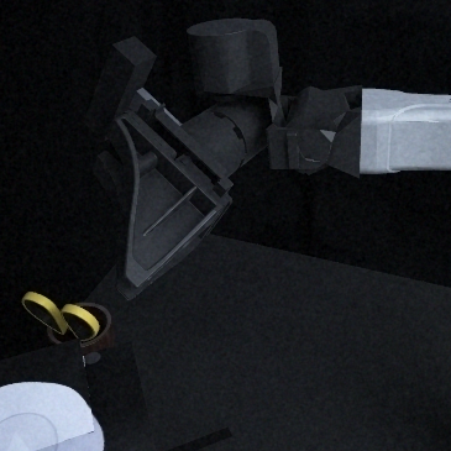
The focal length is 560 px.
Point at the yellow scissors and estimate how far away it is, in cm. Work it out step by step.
Position in the image: (63, 323)
Edges: (23, 296), (96, 333)
Size in the image = √((96 - 23)² + (333 - 296)²) = 82 px
Actual size ≈ 9.0 cm
Distance from the camera = focal length × actual size / size in the image = 560 × 9.0 / 82 = 61.5 cm
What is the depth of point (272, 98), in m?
0.453
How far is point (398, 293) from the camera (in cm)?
91.4
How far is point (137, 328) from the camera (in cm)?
82.2
